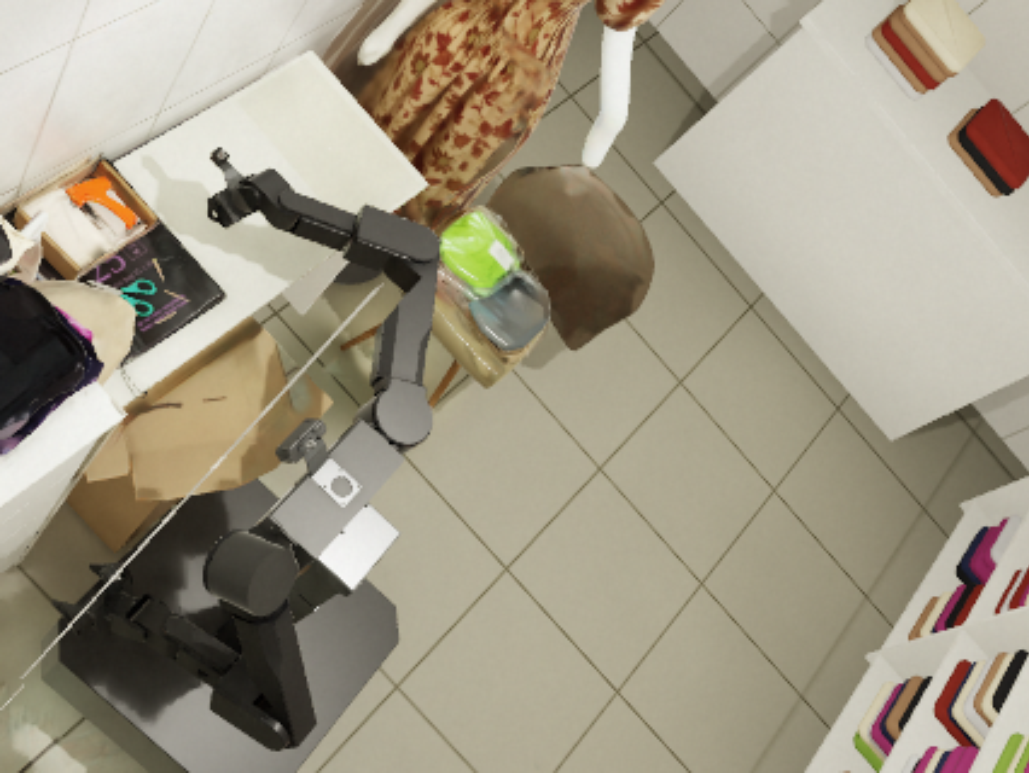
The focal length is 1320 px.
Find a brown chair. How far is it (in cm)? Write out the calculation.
Pixel: (595, 266)
Opposite edges: (536, 166), (622, 320)
Apparent span = √((622 - 536)² + (320 - 166)²) = 176 px
True span ≈ 48.0 cm
Distance = focal length · true span / apparent span = 1320 · 48.0 / 176 = 360.0 cm
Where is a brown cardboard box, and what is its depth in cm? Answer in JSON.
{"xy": [59, 262], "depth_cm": 248.2}
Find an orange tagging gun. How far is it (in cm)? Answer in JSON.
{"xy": [80, 194], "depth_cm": 252.7}
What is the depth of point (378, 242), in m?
2.531
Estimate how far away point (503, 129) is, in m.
3.045
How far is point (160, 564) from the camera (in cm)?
294.6
